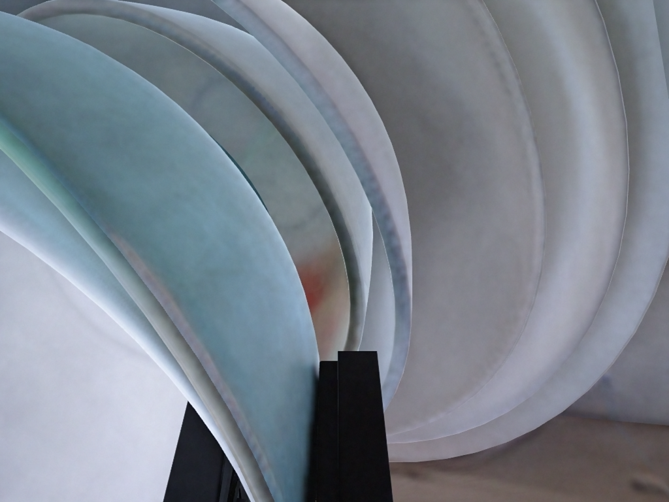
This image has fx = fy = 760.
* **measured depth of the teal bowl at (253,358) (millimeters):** 96
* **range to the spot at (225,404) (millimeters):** 86
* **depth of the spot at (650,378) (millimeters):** 230
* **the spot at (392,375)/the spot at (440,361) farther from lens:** spot at (440,361)
